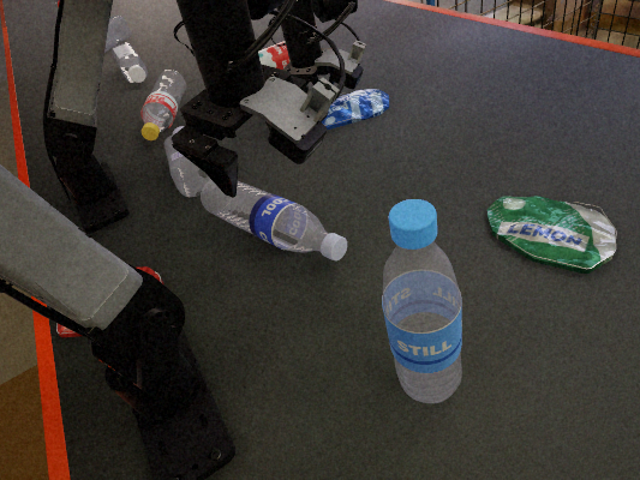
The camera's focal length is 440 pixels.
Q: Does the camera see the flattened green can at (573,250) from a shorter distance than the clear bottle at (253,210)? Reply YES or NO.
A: YES.
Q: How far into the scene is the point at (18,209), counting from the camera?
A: 11.1 in.
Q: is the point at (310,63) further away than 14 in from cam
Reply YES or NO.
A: YES.
